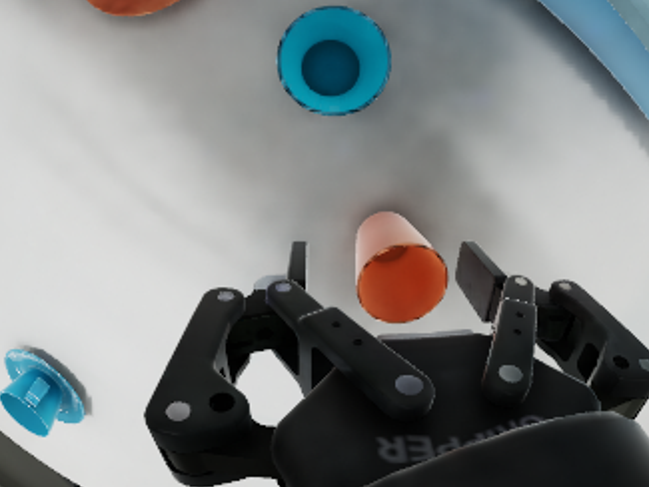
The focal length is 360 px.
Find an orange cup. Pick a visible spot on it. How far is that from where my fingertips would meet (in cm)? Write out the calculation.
Where the fingertips would meet: pixel (382, 252), depth ≈ 17.0 cm
Orange cup: pixel (382, 274), depth ≈ 19.1 cm
Ahead = object depth - fingertip depth = 19.1 - 17.0 = 2.1 cm
Right of the fingertips ≈ 0.4 cm
Down from the fingertips ≈ 1.4 cm
Straight-line distance = sqrt(ahead^2 + right^2 + down^2) = sqrt(2.1^2 + 0.4^2 + 1.4^2) = 2.6 cm
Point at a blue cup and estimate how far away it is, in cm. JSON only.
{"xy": [348, 58], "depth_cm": 16.3}
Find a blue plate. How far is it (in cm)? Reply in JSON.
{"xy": [68, 406], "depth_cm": 25.7}
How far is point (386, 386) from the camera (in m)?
0.069
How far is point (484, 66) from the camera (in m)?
0.166
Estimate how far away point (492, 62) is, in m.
0.165
